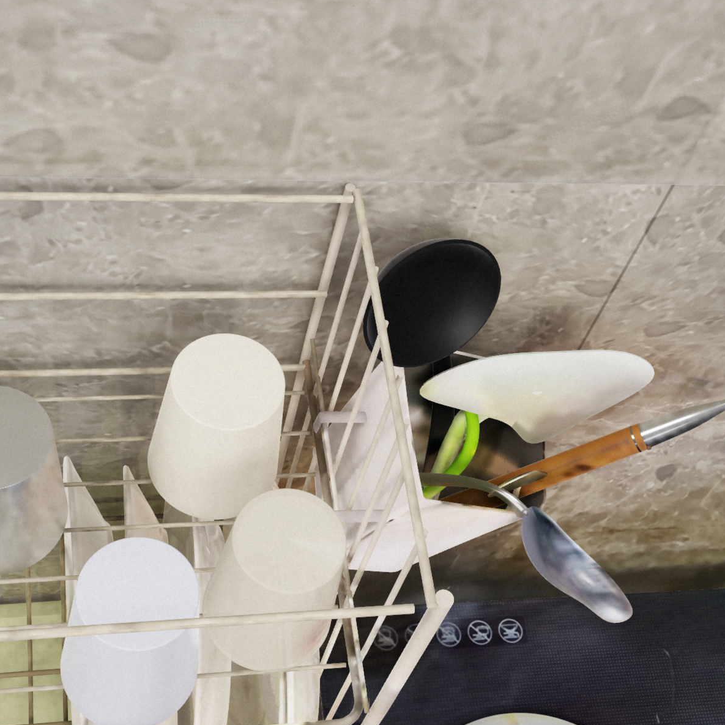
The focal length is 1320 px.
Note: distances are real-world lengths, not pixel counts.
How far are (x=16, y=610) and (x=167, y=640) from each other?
0.480 m

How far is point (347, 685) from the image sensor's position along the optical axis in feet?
2.328

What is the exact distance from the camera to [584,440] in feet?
3.076

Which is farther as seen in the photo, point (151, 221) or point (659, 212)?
point (659, 212)

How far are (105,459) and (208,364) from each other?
22.3 centimetres

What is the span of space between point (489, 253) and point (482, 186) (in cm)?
3.5

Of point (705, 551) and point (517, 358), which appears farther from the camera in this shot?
point (705, 551)

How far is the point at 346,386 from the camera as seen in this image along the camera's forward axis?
827mm

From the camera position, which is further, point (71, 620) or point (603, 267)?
point (603, 267)

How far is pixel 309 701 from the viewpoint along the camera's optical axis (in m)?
0.755

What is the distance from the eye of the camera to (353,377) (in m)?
0.819

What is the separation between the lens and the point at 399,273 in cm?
68.9

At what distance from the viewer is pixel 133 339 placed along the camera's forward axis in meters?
0.749

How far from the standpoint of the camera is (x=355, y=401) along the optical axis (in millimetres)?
672

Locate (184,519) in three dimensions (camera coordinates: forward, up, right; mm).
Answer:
(883, -105, -119)

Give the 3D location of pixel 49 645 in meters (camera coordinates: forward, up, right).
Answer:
(1.014, -0.217, -0.240)

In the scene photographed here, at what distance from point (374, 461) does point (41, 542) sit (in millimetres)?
181
